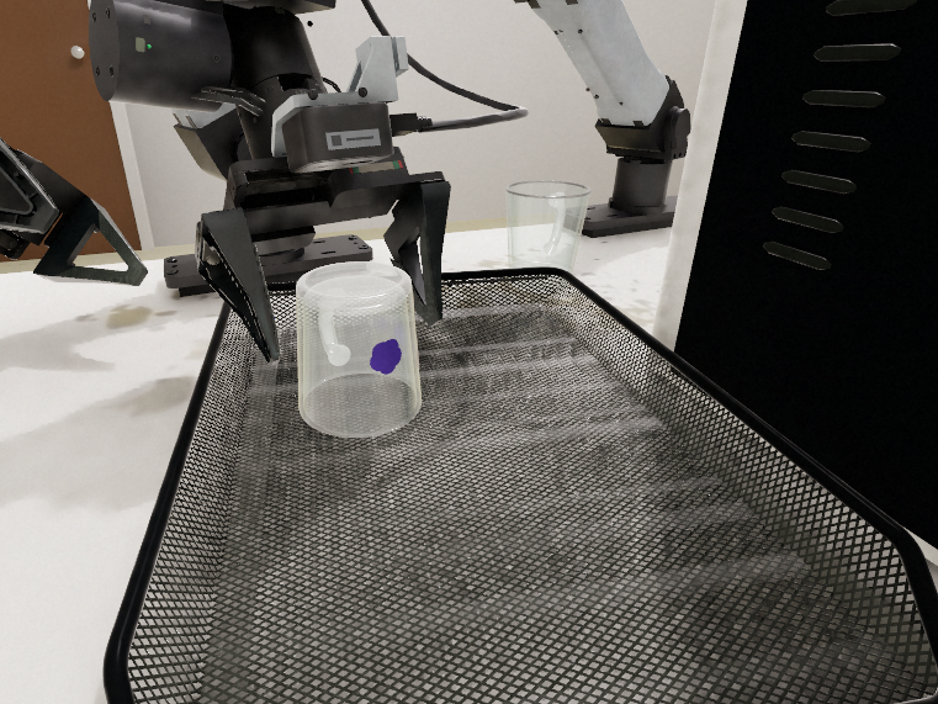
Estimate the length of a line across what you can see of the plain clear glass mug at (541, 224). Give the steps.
Actual size ≈ 6.5 cm
Opposite edges: (506, 222), (582, 228)
Apparent size = √((582 − 506)² + (228 − 222)²) = 76 px
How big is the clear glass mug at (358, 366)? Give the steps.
Actual size ≈ 10.0 cm
Opposite edges: (356, 261), (360, 437)
Apparent size = √((360 − 356)² + (437 − 261)²) = 176 px
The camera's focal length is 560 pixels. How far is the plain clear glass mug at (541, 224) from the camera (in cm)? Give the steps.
Depth = focal length × actual size ÷ apparent size = 560 × 6.5 ÷ 76 = 47.9 cm
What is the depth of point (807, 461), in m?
0.235
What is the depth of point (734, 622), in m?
0.201
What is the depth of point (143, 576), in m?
0.188
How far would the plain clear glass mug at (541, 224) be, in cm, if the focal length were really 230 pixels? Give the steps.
Depth = focal length × actual size ÷ apparent size = 230 × 6.5 ÷ 76 = 19.7 cm
